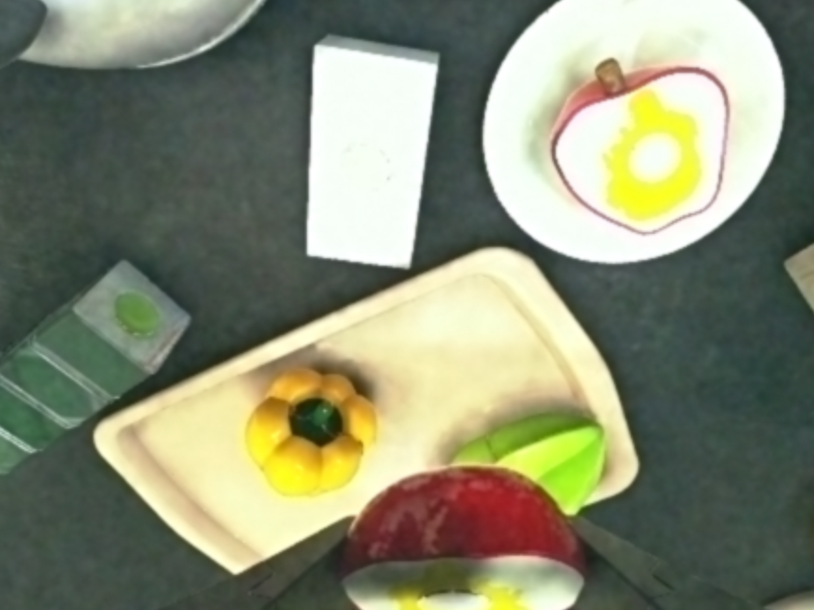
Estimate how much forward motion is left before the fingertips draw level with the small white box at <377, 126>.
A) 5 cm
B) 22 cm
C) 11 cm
A
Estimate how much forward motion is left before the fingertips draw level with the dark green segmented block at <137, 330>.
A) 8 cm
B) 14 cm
A
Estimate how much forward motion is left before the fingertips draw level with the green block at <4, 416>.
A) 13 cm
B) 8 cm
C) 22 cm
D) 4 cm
B
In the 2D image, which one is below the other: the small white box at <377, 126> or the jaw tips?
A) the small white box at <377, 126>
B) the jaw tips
B
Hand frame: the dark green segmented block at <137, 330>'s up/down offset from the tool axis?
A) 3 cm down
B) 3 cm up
B
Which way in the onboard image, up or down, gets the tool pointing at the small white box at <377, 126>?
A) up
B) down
A
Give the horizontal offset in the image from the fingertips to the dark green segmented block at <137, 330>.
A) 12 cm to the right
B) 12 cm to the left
B
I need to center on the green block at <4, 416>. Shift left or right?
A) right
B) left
B
